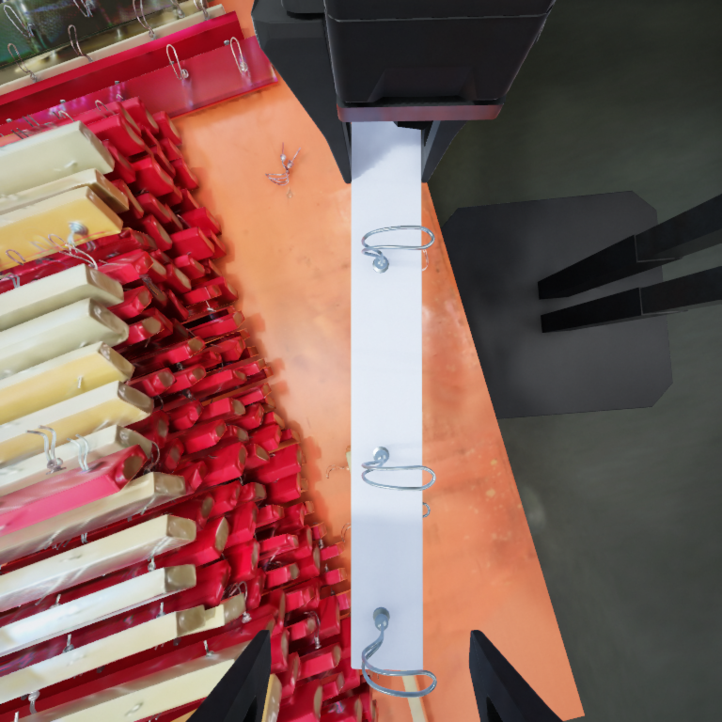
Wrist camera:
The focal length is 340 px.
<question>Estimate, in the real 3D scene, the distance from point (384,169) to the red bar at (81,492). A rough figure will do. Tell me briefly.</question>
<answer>Measured in 3D, the distance from point (384,169) to the red bar at (81,492) is 0.26 meters.</answer>
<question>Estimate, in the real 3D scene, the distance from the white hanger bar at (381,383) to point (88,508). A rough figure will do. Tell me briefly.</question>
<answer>Measured in 3D, the distance from the white hanger bar at (381,383) to point (88,508) is 0.23 meters.</answer>
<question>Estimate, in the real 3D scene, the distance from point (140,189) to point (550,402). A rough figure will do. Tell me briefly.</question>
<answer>Measured in 3D, the distance from point (140,189) to point (550,402) is 1.01 meters.</answer>
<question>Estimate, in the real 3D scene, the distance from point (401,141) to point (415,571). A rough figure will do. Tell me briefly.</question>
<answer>Measured in 3D, the distance from point (401,141) to point (415,571) is 0.21 meters.</answer>
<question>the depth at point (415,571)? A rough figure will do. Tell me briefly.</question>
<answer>Looking through the camera, point (415,571) is about 0.16 meters away.</answer>
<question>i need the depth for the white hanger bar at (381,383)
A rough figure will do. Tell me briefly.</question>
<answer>The white hanger bar at (381,383) lies at roughly 0.16 meters from the camera.</answer>
